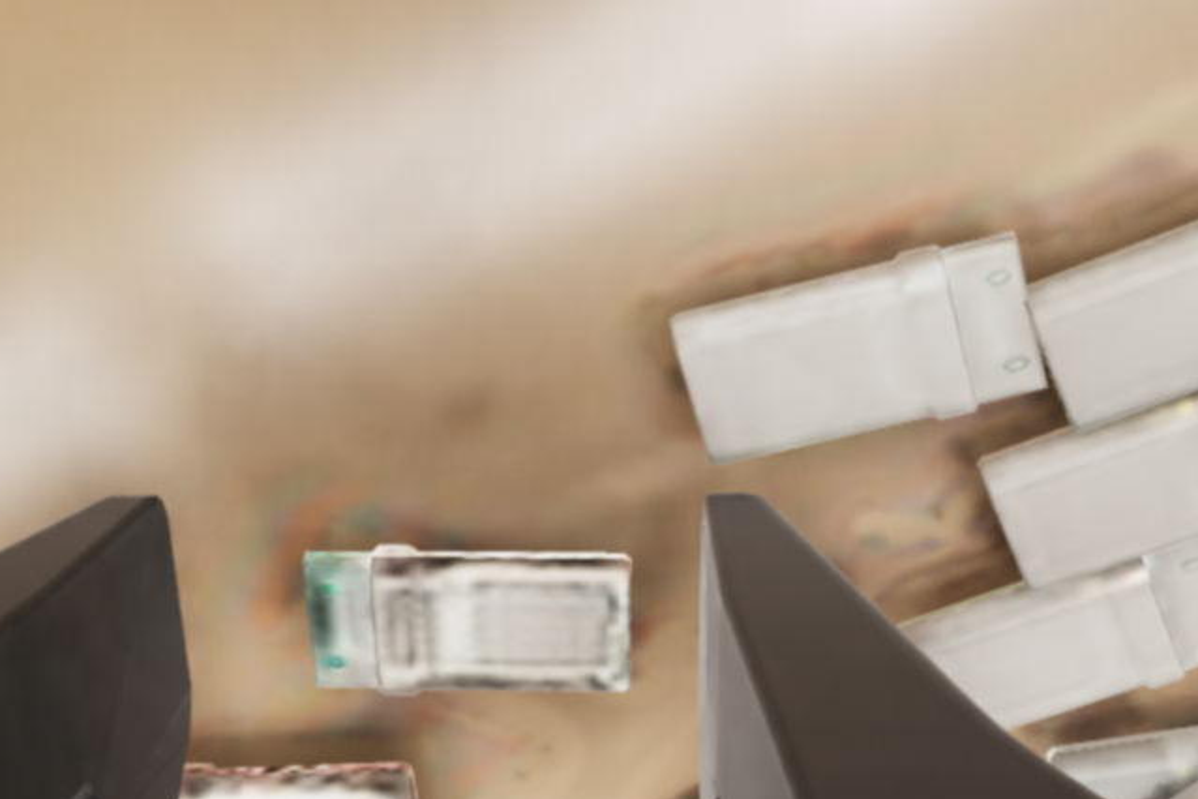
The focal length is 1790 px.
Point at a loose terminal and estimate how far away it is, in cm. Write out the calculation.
Location: (439, 597)
Endpoints: (309, 620), (629, 620)
Span in the image = 629 - 309 = 320 px
True span ≈ 1.7 cm
Distance = focal length × true span / span in the image = 1790 × 1.7 / 320 = 9.5 cm
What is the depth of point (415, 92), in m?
0.083
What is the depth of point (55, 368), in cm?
9.0
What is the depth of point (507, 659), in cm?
9.2
